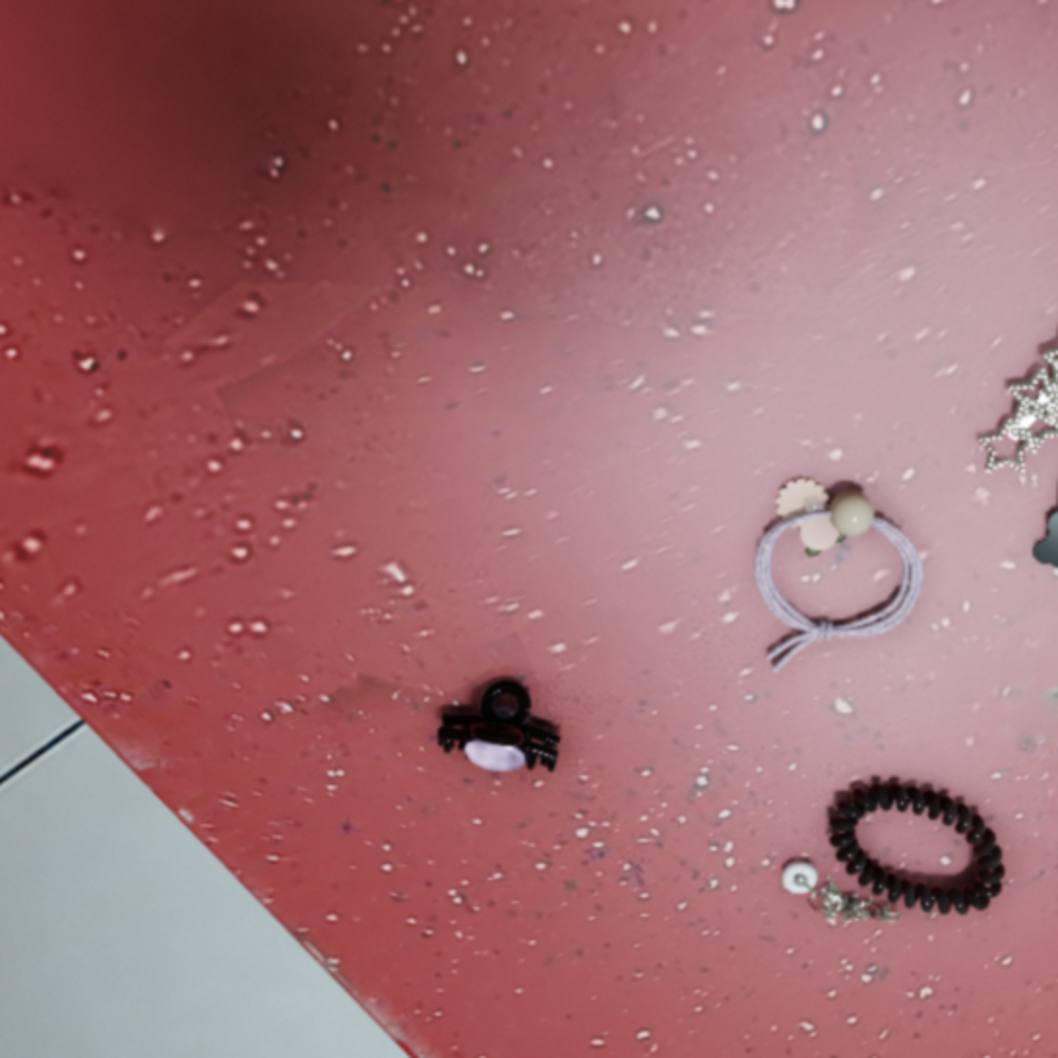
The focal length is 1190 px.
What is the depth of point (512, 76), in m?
0.349
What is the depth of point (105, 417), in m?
0.382
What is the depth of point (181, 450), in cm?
38.6
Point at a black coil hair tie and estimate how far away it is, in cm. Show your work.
Location: (843, 853)
Endpoints: (829, 824), (1005, 872)
Apparent size = √((1005 - 829)² + (872 - 824)²) = 182 px
Actual size ≈ 6.5 cm
Distance from the camera = focal length × actual size / apparent size = 1190 × 6.5 / 182 = 42.5 cm
